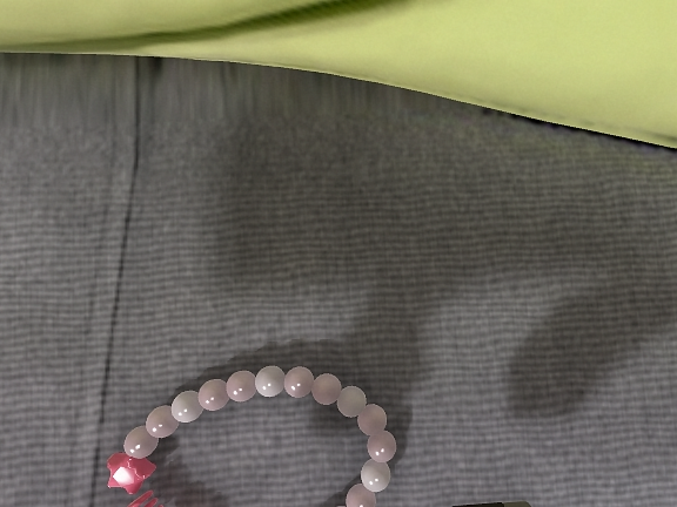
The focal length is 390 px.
Estimate depth: the bead bracelet @ (x=122, y=466).
A) 5 cm
B) 9 cm
C) 2 cm
Answer: B
How much distance separates the camera from pixel (x=669, y=121)?
A) 10 cm
B) 17 cm
Answer: A
Guess how far pixel (x=537, y=76) is from the lens.
A) 4 cm
B) 10 cm
Answer: B
Less than 6 cm between the lens and pixel (x=619, y=73)?
A) No
B) Yes
Answer: A
Estimate the camera's range to pixel (x=622, y=6).
A) 21 cm
B) 9 cm
C) 13 cm
Answer: B
Camera distance of pixel (x=600, y=29)?
A) 16 cm
B) 9 cm
Answer: B
What depth would a depth sensor at the camera report for pixel (x=395, y=36)?
A) 9 cm
B) 5 cm
Answer: A
